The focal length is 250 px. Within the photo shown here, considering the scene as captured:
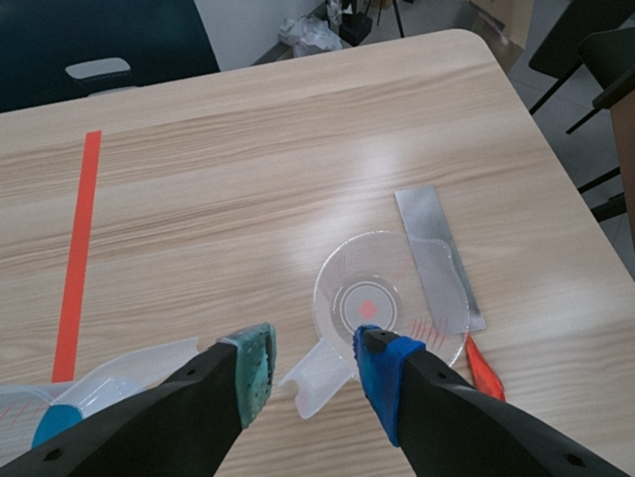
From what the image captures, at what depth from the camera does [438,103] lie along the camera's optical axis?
310 millimetres

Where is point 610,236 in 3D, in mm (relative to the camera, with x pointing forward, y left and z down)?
(1002, -1183, -8)

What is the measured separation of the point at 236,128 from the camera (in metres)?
0.311

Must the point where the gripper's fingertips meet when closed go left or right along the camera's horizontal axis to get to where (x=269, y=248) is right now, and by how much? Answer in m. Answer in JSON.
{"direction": "left", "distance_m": 0.050}

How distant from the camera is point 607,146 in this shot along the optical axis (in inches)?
44.73

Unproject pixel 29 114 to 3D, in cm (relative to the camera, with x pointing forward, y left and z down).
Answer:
(33.4, 38.8, -16.6)

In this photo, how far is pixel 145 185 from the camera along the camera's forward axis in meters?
0.290

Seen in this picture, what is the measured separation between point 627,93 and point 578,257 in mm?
422

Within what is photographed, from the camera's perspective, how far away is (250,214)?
0.893ft

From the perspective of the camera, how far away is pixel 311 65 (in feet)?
1.118

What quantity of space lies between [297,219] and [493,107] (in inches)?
10.96

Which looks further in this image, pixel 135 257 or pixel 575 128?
pixel 575 128

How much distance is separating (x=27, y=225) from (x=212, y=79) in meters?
0.280

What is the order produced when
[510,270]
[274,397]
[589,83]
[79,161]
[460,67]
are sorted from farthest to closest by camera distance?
1. [589,83]
2. [460,67]
3. [79,161]
4. [510,270]
5. [274,397]

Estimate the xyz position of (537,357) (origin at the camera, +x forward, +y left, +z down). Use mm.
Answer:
(216, -192, 103)

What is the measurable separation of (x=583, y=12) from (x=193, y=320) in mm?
1807

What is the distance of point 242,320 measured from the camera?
0.777ft

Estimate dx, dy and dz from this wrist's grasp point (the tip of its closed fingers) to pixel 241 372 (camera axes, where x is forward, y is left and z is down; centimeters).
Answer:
(-3.1, 2.2, 0.2)

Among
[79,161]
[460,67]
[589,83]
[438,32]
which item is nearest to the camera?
[79,161]

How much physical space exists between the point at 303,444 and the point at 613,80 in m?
1.140

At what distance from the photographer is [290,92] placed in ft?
1.072

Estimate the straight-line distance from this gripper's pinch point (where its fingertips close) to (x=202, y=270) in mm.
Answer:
191

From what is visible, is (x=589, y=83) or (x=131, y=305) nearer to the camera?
(x=131, y=305)

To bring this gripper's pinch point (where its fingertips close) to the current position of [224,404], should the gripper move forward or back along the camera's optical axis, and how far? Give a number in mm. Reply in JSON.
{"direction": "back", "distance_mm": 36}

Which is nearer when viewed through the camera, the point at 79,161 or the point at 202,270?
the point at 202,270

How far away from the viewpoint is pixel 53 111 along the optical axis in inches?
13.15

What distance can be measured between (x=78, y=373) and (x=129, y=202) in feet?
0.570
